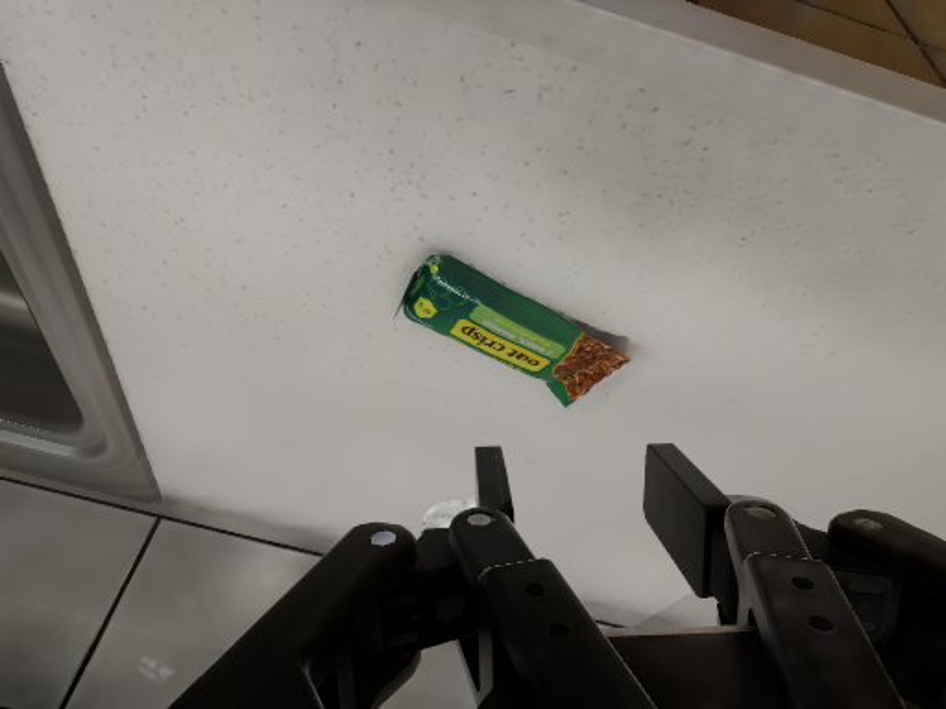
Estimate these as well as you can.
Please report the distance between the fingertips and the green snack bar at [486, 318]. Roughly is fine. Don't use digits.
seventeen centimetres
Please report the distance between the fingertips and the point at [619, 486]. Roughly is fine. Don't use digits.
thirty-four centimetres
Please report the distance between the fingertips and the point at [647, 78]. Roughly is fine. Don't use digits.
seventeen centimetres
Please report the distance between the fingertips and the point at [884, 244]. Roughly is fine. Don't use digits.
twenty-two centimetres
